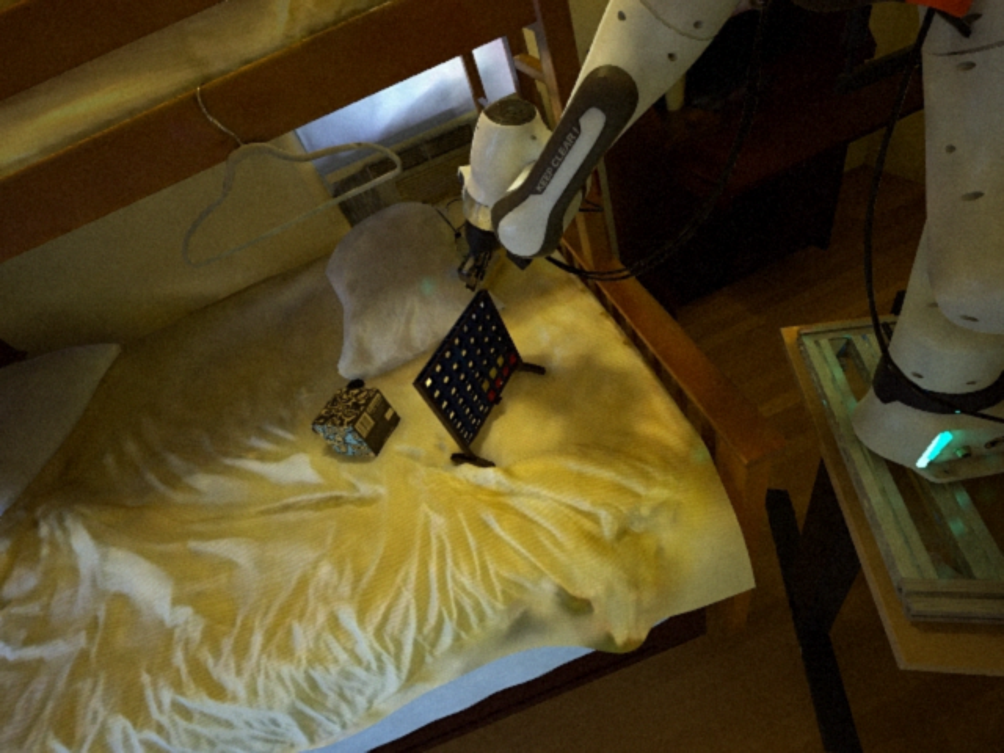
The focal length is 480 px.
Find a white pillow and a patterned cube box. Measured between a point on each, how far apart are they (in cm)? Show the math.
White pillow: at (413, 287), depth ~ 126.9 cm
Patterned cube box: at (361, 411), depth ~ 104.1 cm
Difference across the image ~ 32.0 cm
Depth difference = 126.9 - 104.1 = 22.8 cm
Straight-line distance = sqrt(difference across the image**2 + depth difference**2) = sqrt(32.0**2 + 22.8**2) = 39.3 cm
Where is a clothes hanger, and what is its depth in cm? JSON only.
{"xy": [234, 160], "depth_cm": 79.2}
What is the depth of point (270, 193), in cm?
184.4
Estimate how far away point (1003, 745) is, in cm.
103.6
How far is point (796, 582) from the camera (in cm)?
116.5
